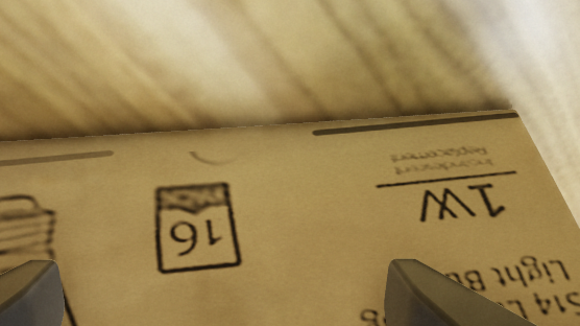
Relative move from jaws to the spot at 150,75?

Estimate: 0.7 inches to the left, 0.4 inches up and 2.4 inches forward.

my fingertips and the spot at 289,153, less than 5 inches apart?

Yes

